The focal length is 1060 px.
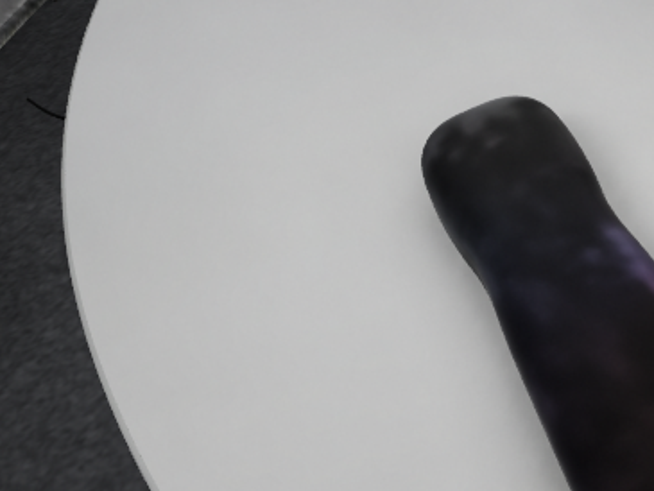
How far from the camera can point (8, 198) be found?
73.19 inches

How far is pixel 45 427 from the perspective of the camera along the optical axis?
141.8 centimetres

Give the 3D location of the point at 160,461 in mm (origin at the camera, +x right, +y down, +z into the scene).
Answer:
(-45, 60, 308)

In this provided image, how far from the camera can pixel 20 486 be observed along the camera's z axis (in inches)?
53.35

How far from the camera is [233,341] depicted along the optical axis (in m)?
0.33

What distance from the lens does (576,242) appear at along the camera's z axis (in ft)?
0.91

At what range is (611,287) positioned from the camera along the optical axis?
0.860 feet

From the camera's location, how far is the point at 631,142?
0.34m

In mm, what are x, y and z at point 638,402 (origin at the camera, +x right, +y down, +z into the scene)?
(71, 36, 234)

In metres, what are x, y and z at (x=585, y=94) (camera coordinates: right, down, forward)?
(0.092, -0.054, 0.368)

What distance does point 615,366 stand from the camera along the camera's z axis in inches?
9.60

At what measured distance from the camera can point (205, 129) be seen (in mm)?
431
